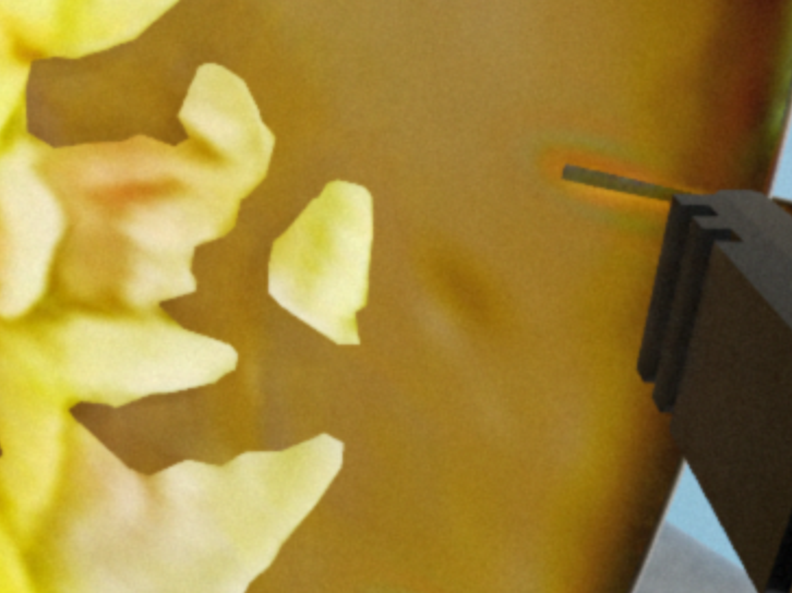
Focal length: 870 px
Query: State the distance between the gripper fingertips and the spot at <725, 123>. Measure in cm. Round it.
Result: 11 cm
